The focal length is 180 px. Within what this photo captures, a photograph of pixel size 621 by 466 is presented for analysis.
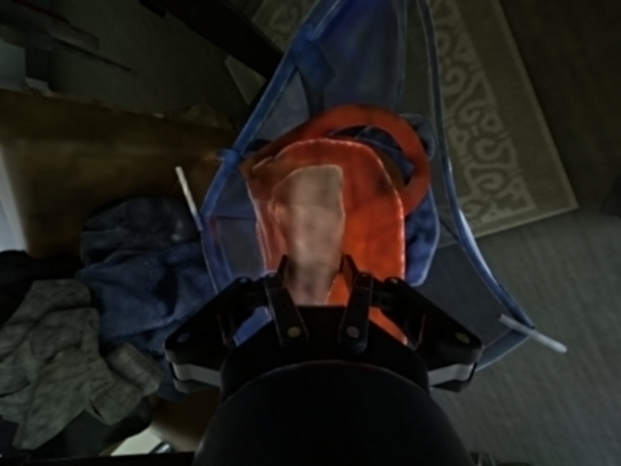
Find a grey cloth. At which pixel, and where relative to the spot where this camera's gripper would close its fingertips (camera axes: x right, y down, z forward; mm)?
(50,329), offset (-375, 109, 81)

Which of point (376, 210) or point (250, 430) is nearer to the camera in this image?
point (250, 430)

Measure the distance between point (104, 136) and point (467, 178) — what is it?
898 millimetres

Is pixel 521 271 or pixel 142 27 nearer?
pixel 521 271

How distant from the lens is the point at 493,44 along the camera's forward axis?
0.47 meters

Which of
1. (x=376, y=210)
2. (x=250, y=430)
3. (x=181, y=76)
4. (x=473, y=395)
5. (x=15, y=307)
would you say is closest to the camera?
(x=250, y=430)

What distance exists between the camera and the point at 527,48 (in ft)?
1.49

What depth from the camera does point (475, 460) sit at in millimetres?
898

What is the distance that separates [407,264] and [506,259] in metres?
0.63

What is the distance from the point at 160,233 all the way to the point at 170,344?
45.0 centimetres

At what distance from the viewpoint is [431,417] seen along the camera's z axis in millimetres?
41

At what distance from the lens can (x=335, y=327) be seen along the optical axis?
90mm

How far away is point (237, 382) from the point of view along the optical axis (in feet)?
0.22

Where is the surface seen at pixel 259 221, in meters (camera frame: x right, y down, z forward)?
(-0.064, -0.014, 0.231)

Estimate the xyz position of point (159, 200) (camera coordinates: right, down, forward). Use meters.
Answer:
(-0.366, -0.079, 0.446)

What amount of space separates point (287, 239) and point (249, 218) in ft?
0.66

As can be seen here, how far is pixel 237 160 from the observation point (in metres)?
0.21

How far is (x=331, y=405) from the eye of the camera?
3.8 cm
